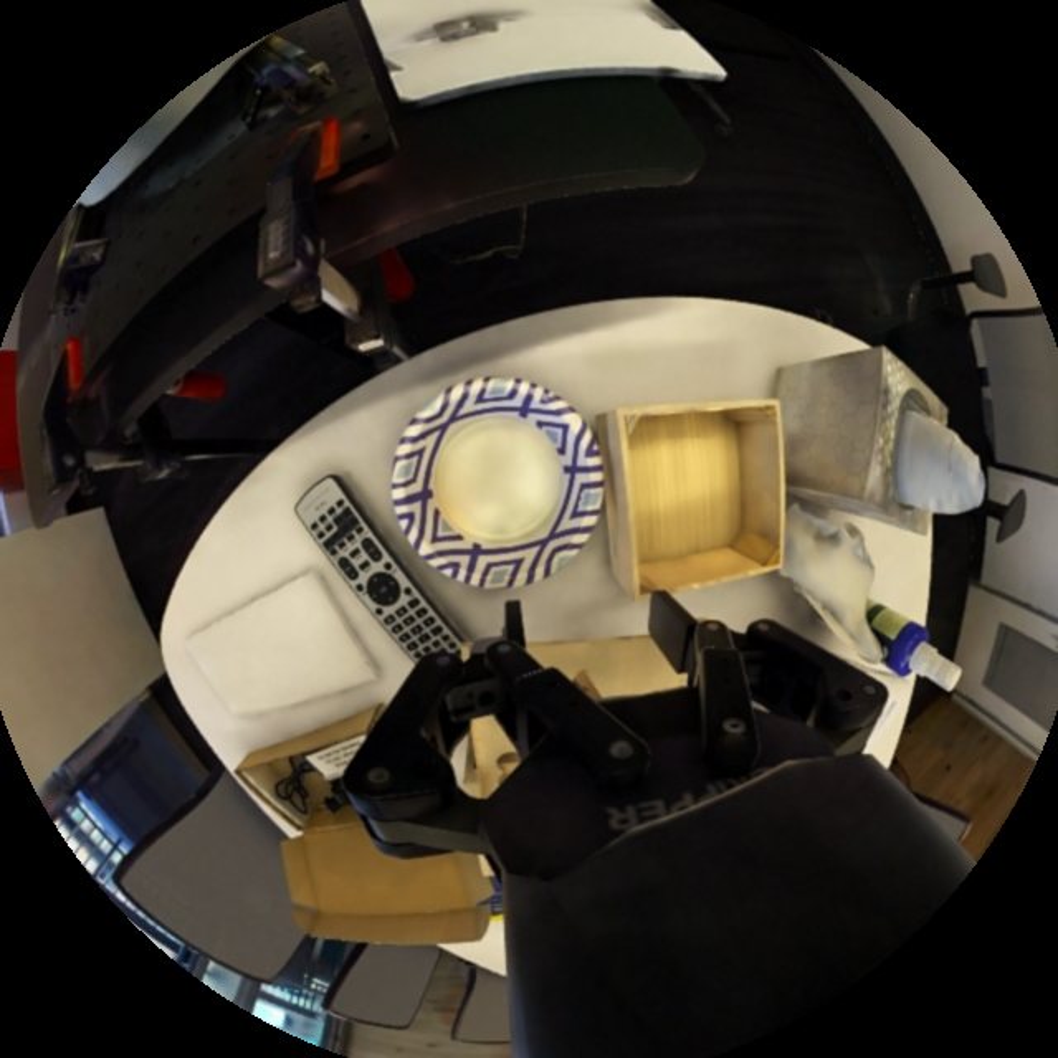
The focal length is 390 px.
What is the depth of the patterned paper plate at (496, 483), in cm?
27.4
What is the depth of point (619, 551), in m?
0.286
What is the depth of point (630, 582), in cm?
26.3
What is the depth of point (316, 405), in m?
0.965
